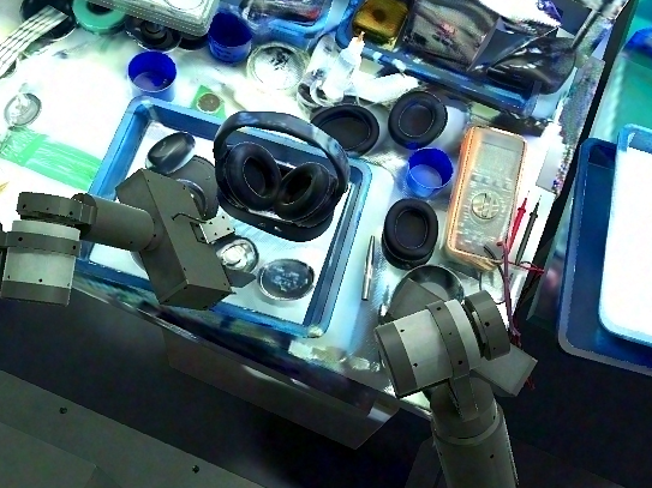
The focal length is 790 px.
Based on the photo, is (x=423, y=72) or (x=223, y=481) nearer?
(x=423, y=72)

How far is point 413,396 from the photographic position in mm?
1026

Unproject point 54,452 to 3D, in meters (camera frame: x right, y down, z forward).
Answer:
(-0.165, 0.127, 0.488)

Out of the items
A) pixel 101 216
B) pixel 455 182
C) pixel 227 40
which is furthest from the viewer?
pixel 227 40

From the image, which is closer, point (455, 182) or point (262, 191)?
point (262, 191)

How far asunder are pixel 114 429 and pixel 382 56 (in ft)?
2.545

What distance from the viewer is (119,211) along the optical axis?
81.6 centimetres

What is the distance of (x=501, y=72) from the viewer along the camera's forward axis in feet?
3.958

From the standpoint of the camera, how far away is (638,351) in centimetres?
110.2

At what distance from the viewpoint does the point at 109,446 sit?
1369 mm

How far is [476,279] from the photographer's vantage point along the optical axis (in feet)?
3.614

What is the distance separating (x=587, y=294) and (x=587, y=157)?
0.683 feet

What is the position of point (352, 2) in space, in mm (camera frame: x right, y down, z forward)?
(41, -370, 1218)

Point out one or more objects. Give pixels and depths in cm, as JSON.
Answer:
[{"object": "small white container", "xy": [322, 55], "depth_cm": 118.7}, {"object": "black headphones", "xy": [246, 179], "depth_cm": 103.0}]

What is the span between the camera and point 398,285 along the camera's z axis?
1.069 meters

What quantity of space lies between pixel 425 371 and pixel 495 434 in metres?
0.104

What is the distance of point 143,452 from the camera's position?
4.501ft

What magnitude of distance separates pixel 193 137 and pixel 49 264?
42.3 cm
